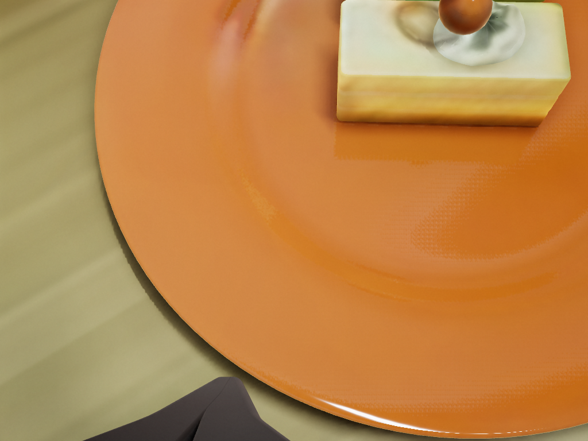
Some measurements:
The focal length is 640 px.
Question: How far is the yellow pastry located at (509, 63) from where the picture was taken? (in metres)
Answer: approximately 0.182 metres

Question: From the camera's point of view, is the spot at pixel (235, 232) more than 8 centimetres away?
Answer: yes

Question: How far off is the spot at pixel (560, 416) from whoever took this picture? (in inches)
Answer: approximately 6.3 inches

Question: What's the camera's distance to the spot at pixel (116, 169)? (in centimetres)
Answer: approximately 19.0 centimetres

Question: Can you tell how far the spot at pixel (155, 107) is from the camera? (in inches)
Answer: approximately 7.9 inches

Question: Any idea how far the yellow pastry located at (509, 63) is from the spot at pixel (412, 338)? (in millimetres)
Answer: approximately 83 millimetres

